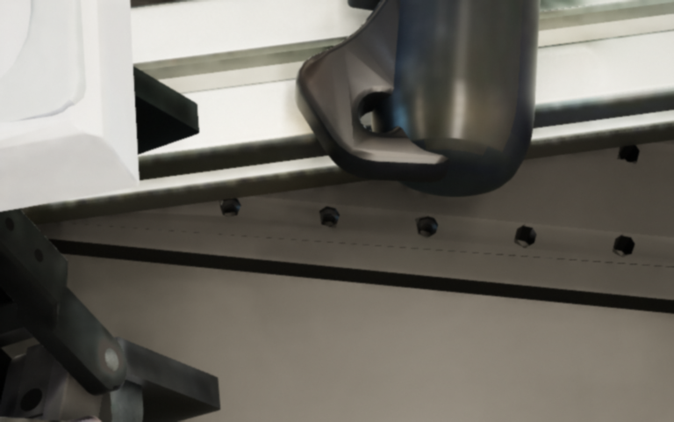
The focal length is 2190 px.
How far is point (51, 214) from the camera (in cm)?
54.8
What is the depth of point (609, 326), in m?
0.57
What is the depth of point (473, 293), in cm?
56.7
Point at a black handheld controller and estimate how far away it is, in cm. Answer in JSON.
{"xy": [461, 121], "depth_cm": 48.4}
